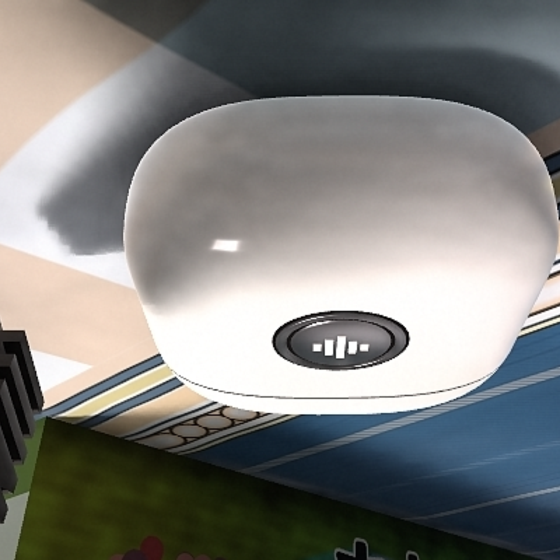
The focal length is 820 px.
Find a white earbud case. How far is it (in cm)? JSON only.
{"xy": [346, 311], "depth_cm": 8.4}
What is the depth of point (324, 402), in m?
0.11
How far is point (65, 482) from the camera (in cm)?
16.8
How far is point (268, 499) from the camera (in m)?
0.21
